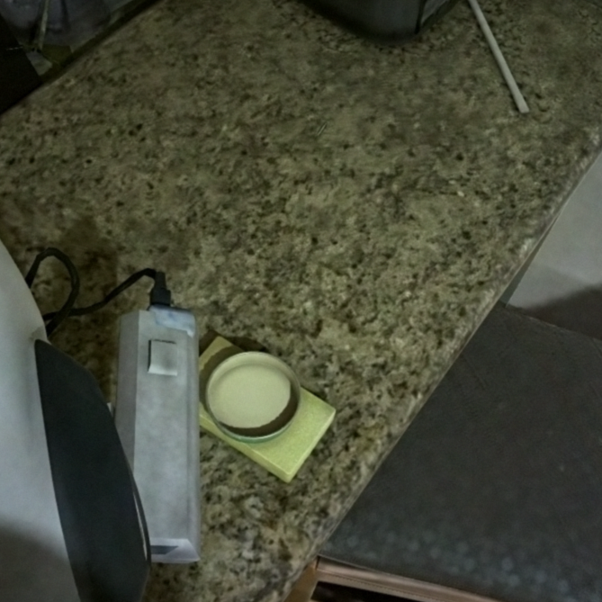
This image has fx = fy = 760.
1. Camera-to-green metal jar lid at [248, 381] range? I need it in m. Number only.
0.603
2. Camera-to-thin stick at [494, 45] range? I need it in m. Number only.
0.866
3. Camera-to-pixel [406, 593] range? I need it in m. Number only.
0.931
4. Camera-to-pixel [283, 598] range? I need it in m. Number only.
0.552
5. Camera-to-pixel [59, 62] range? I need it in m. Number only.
0.910
